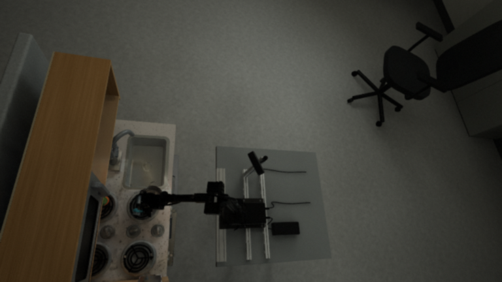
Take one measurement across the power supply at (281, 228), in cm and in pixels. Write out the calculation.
Real size ≈ 13.2 cm
Edge pixels: (272, 229), (299, 228)
Apparent size = √((299 - 272)² + (229 - 228)²) = 27 px
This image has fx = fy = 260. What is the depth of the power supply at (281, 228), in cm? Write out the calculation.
Distance = focal length × real size / apparent size = 260 × 13.2 / 27 = 127.1 cm
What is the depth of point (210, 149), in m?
1.974
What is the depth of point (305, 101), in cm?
243.8
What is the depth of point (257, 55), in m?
2.471
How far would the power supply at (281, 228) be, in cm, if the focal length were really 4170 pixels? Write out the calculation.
Distance = focal length × real size / apparent size = 4170 × 13.2 / 27 = 2038.7 cm
